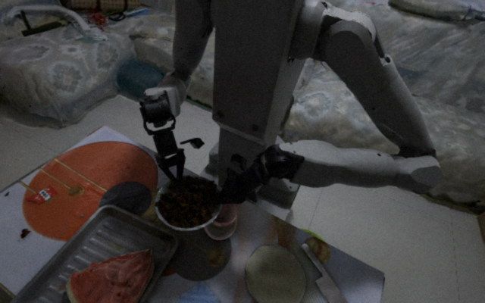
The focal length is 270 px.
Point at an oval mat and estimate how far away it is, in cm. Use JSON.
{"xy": [286, 272], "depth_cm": 81.7}
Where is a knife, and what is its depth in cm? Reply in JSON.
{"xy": [329, 292], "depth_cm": 79.0}
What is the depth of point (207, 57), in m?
1.988
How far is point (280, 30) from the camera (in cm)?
60.2
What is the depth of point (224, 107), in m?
0.819
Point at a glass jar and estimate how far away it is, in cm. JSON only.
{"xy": [227, 229], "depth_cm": 83.1}
